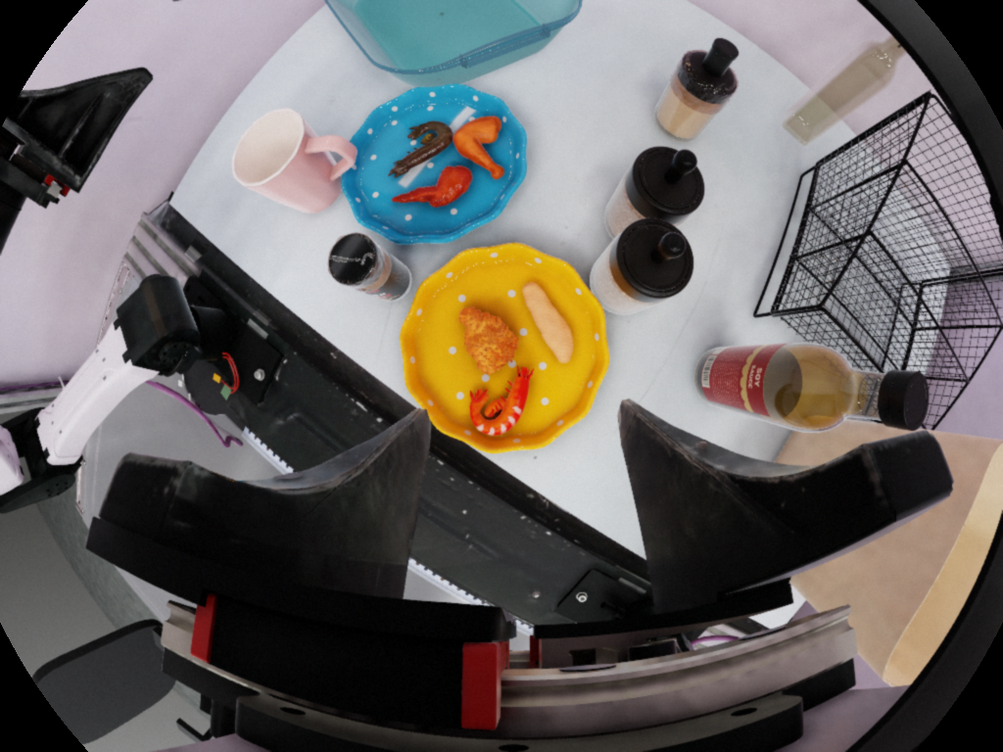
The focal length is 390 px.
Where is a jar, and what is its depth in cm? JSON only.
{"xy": [689, 127], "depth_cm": 31.5}
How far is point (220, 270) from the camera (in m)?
0.390
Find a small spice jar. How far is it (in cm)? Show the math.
Position in the image: (397, 285)
Endpoints: (381, 299), (402, 262)
Size in pixels = sqrt((402 - 381)**2 + (299 - 262)**2) = 43 px
Physical size ~ 4.0 cm
Depth = focal length * physical size / size in pixels = 390 * 4.0 / 43 = 36.3 cm
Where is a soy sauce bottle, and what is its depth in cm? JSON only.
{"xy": [735, 374], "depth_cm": 27.7}
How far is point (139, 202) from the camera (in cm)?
36.9
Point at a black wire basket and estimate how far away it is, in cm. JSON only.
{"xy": [842, 149], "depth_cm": 25.3}
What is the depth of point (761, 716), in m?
0.017
